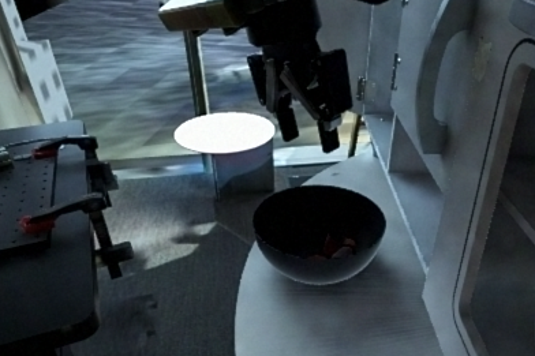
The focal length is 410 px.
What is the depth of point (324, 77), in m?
0.382
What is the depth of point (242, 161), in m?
2.025
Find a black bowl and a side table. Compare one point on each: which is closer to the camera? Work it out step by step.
Black bowl: at (300, 235), depth: about 59.8 cm
Side table: at (238, 156), depth: about 200.4 cm
Depths: 59.8 < 200.4
Closer: black bowl
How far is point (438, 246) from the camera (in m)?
0.362
